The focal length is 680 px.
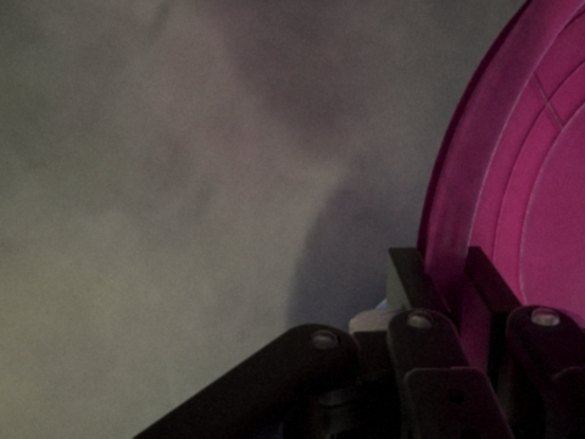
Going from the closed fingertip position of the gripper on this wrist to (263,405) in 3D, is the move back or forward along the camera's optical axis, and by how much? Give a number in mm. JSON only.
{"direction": "back", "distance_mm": 68}

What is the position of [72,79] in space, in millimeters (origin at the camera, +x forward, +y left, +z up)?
(211, 69, 44)

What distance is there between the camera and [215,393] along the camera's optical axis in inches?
4.07

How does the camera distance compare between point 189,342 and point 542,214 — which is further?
point 189,342

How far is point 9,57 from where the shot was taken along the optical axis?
19.9 centimetres

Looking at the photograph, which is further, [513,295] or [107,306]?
[107,306]

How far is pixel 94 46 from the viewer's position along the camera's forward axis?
0.212 m

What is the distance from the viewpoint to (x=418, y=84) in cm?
29.8

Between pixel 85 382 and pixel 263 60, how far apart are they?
13.3 centimetres

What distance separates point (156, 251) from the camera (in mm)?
245

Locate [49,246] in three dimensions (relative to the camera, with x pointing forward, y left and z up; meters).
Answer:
(0.221, 0.080, -0.009)

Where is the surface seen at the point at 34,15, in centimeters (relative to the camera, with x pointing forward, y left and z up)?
(20.0, 7.7, 6.1)

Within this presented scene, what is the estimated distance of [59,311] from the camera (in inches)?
9.03

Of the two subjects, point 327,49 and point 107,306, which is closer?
point 107,306

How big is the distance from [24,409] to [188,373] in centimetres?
6.3

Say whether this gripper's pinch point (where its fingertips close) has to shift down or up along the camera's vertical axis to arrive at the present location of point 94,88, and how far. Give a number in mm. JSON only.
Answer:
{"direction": "up", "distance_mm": 58}

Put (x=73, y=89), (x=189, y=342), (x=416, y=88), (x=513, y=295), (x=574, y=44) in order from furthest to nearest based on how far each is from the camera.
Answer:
(x=416, y=88)
(x=189, y=342)
(x=73, y=89)
(x=574, y=44)
(x=513, y=295)

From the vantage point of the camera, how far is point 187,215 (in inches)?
9.77

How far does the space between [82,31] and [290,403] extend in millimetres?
150

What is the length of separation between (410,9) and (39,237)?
0.173m

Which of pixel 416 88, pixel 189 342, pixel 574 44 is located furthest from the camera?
pixel 416 88

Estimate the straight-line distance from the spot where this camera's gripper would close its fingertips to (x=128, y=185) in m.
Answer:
0.114

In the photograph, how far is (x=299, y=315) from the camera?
294 mm

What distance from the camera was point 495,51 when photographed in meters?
0.159

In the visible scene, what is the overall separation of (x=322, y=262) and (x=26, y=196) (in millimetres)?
129

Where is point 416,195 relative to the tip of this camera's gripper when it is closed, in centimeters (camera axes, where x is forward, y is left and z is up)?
(14.6, -2.2, 2.7)

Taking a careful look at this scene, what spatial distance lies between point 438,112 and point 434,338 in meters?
0.209
